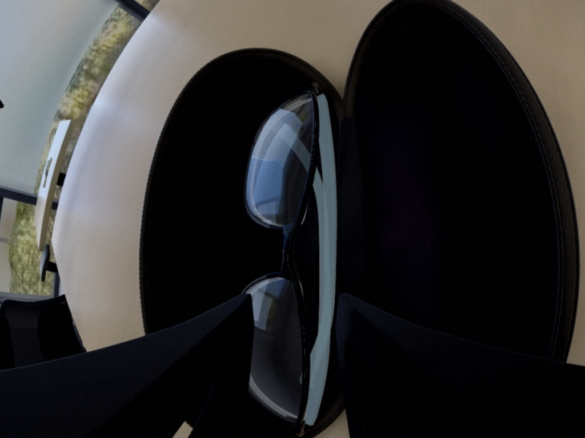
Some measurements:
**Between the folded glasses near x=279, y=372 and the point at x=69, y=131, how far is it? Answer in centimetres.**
122.3 cm.

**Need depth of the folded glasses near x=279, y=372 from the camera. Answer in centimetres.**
7.4 cm.

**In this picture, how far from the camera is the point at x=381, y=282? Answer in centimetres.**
8.7 cm.

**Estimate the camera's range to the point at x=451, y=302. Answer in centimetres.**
7.2 cm.

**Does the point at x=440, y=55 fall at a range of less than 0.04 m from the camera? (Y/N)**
N.

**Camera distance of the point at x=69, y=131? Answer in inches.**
28.9 in.

